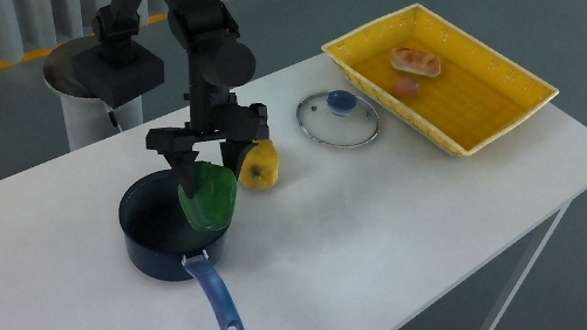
what is distance between the green bell pepper at 204,205 and the dark blue pot at 179,259
Round it. Answer in a sentence.

The actual distance between the green bell pepper at 204,205 and the dark blue pot at 179,259 is close to 0.1 m.

Please tell me the depth of the green bell pepper at 204,205 as seen from the camera. Round it. Answer in a sentence.

The image puts the green bell pepper at 204,205 at a depth of 0.9 m.

How far is the clear glass lid at 360,123 from me, looking through this camera? Round it. Answer in a sentence.

The clear glass lid at 360,123 sits 1.3 m from the camera.

Next, the distance between the clear glass lid at 360,123 and the spot at pixel 109,62. Round it. Answer in a sentence.

Between the clear glass lid at 360,123 and the spot at pixel 109,62, the distance is 0.6 m.

Work out how far the spot at pixel 400,50 is from the camera's viewpoint. Round it. Answer in a sentence.

The spot at pixel 400,50 is at a depth of 1.4 m.

Distance, the spot at pixel 360,87 to the yellow basket at 459,109? Round it. Answer in a sentence.

Measured in 3D, the distance from the spot at pixel 360,87 to the yellow basket at 459,109 is 0.2 m.

From the spot at pixel 390,56, how far is the spot at pixel 156,63? Round it. Answer in a sentence.

The segment joining the spot at pixel 390,56 and the spot at pixel 156,63 has a length of 0.5 m.

